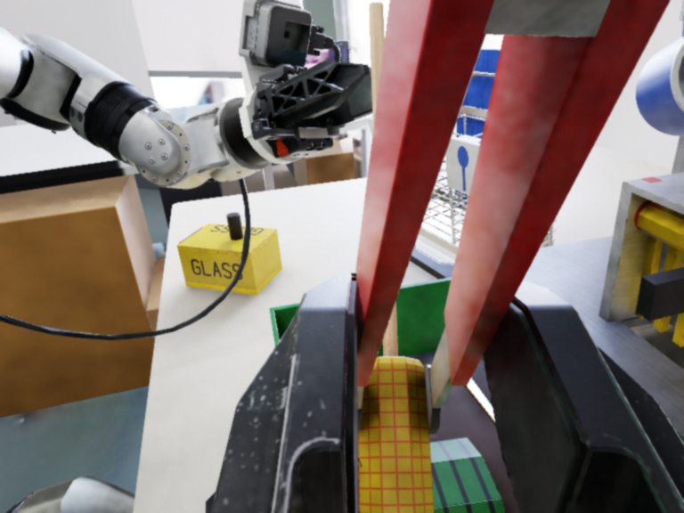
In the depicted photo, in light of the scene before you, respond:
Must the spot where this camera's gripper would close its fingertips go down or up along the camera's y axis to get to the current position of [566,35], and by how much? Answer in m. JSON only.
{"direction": "up", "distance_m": 0.019}

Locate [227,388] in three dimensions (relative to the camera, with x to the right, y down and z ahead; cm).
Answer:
(-9.4, 10.9, 41.9)

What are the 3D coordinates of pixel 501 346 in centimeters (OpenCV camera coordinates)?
(2.7, 1.5, 8.5)

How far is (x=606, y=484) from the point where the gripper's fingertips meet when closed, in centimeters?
5.6

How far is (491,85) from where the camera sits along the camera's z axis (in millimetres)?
526

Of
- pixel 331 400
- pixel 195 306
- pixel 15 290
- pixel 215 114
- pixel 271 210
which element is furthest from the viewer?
pixel 15 290

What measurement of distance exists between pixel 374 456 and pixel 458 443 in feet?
0.418

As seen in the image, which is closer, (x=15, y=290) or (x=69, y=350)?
(x=15, y=290)

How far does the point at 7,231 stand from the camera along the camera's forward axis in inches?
52.18

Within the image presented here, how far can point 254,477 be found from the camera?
60mm

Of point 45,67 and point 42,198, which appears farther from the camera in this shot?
point 42,198

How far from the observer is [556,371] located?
6.4 centimetres

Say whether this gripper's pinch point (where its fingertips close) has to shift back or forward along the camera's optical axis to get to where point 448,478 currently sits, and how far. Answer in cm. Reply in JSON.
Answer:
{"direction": "forward", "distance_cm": 15.2}

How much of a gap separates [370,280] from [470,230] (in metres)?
0.023

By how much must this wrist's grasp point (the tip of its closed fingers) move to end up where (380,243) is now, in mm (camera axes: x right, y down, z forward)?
(-11, -7, -50)

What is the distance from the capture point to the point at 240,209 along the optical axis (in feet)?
2.639

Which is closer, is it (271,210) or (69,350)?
(271,210)

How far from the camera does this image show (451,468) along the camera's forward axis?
0.264 meters

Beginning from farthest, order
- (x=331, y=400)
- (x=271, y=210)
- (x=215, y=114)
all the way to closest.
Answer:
(x=271, y=210) > (x=215, y=114) > (x=331, y=400)

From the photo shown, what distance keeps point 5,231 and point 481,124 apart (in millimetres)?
1287

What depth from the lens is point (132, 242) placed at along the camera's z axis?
150.1cm

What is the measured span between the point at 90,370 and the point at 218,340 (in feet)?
4.186

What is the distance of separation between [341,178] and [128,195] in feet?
2.425

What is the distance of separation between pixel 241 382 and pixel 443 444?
196mm

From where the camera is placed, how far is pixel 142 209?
1769mm

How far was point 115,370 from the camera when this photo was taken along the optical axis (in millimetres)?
1569

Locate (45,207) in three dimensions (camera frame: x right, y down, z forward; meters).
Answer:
(-0.814, -0.133, 1.396)
